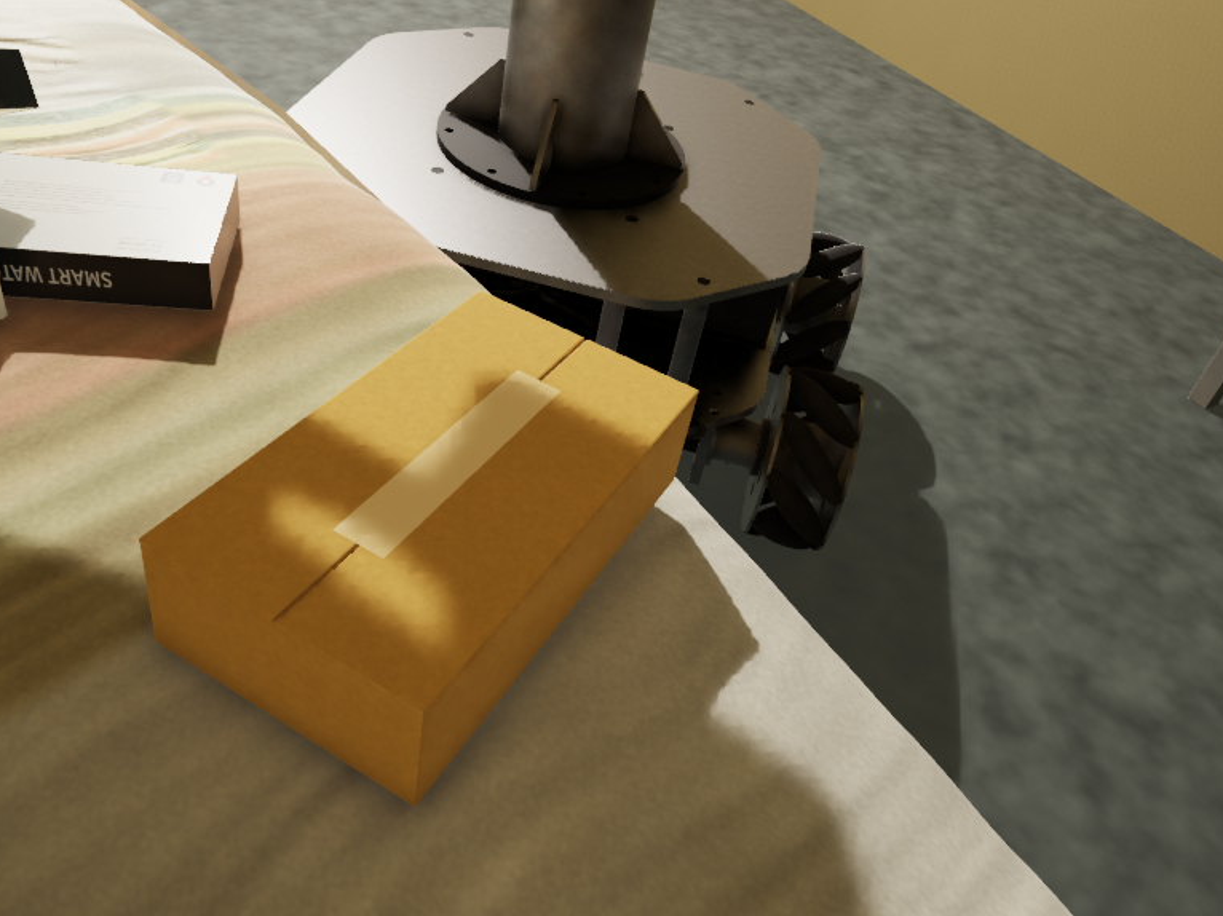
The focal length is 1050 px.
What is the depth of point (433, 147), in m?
1.02
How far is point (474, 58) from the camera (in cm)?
120.2
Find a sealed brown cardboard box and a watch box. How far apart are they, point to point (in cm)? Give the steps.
Sealed brown cardboard box: at (281, 599), depth ≈ 34.0 cm
Watch box: at (55, 206), depth ≈ 53.9 cm
Gap in the image plane ≈ 24.3 cm
Depth gap = 53.9 − 34.0 = 19.9 cm
Straight-line distance = √(gap in the image plane² + depth gap²) = √(24.3² + 19.9²) = 31.4 cm
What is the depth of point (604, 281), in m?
0.88
